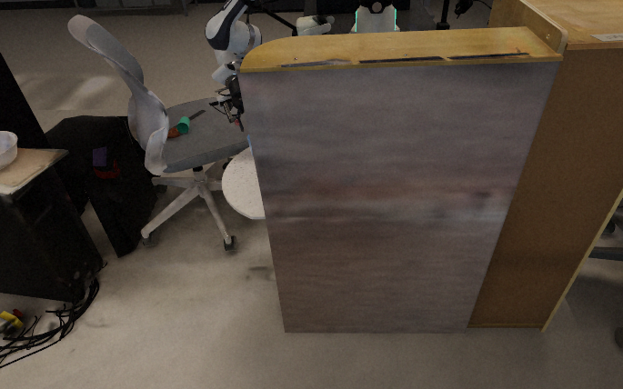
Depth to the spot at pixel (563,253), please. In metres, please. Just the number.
1.2
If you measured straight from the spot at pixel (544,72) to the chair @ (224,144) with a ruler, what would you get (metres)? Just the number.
1.1
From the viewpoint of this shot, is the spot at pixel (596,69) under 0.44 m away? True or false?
false
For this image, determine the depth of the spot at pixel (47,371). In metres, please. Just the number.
1.4
